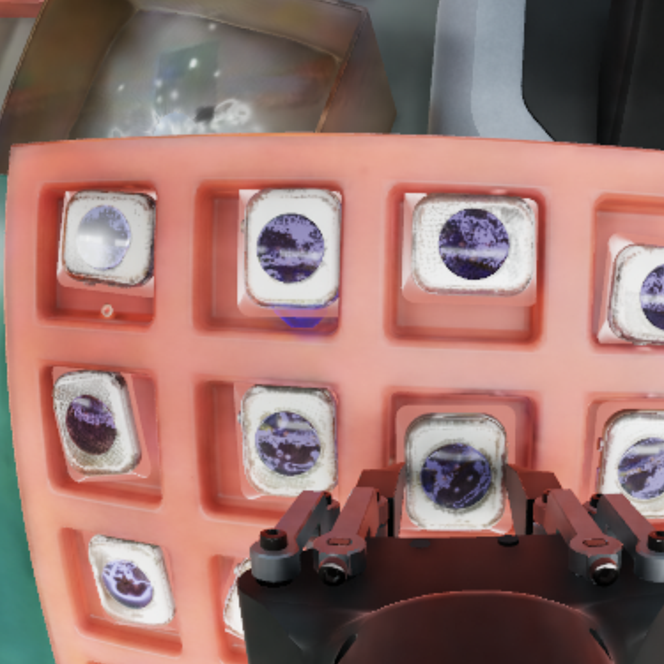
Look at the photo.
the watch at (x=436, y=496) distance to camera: 0.223 m.
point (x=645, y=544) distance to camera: 0.109 m.
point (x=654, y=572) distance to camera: 0.103 m.
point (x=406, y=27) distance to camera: 0.956 m.
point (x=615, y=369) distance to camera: 0.211 m.
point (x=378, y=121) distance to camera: 0.840 m.
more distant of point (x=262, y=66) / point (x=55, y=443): Point (x=262, y=66).
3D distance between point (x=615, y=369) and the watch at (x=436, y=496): 0.081 m.
